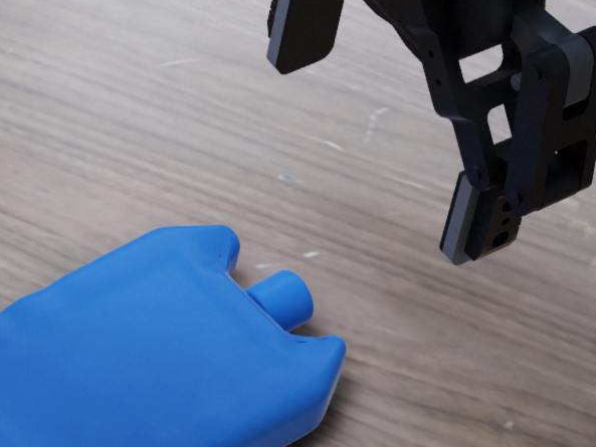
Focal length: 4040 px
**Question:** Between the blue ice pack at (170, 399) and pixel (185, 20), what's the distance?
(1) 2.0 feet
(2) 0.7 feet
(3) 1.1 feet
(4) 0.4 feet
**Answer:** (2)

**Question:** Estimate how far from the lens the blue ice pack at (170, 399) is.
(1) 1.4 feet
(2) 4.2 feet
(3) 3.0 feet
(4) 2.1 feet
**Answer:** (2)

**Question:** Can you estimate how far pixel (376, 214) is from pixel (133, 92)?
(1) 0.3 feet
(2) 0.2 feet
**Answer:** (1)

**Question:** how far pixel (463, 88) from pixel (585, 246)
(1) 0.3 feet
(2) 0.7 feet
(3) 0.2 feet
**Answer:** (2)

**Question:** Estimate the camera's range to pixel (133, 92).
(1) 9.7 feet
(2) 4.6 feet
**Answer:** (2)

